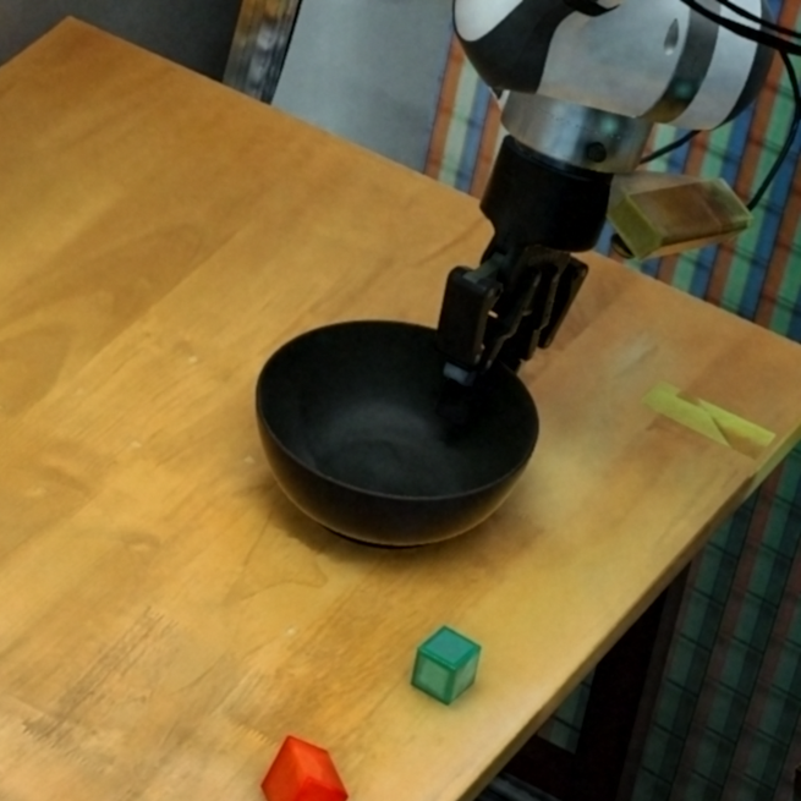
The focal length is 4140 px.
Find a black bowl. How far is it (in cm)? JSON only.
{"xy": [332, 380], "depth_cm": 253.9}
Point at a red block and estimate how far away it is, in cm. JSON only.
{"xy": [319, 800], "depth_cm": 227.3}
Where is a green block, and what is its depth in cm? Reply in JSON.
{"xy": [450, 678], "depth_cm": 236.1}
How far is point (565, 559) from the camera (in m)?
2.486
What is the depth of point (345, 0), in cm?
329.8
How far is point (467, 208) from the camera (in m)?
2.748
